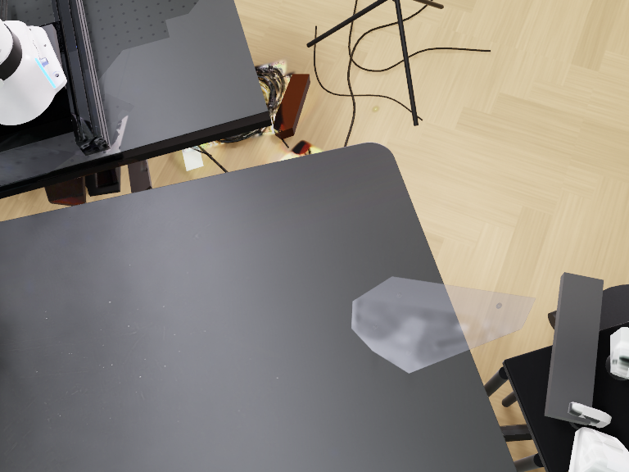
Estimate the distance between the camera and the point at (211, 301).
Maybe 1.20 m.

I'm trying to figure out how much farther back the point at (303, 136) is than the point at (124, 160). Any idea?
Something like 0.87 m.

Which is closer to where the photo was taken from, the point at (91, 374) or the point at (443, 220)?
The point at (91, 374) is nearer.

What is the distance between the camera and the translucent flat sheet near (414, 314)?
It's roughly 1.15 m from the lens.

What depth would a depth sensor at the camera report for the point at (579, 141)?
2.10 m, roughly.

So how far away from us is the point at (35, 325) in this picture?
The point at (35, 325) sits about 1.20 m away.

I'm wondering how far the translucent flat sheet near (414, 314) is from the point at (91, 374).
Roughly 0.57 m in a straight line.

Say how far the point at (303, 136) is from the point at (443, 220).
Just about 0.53 m.

